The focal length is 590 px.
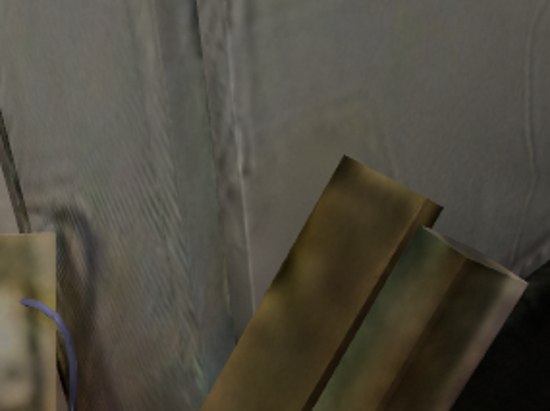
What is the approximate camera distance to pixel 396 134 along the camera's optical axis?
35.7 centimetres

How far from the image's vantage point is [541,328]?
449mm

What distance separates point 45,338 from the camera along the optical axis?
1.335 ft

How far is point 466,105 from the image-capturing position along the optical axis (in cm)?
40.1

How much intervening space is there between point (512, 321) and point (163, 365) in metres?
0.257

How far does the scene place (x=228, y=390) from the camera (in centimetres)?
29.8

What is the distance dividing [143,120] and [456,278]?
0.521 feet

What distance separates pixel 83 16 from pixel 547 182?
40.8 cm

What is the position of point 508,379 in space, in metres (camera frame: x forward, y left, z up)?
(0.407, -0.148, -0.110)

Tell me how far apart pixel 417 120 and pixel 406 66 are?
0.038 meters

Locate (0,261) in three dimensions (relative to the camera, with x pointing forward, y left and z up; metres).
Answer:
(0.384, 0.188, -0.038)

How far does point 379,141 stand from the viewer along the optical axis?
34.8 cm

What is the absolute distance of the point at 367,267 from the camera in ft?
0.838

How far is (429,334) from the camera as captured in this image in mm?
212

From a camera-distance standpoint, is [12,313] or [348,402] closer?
[348,402]
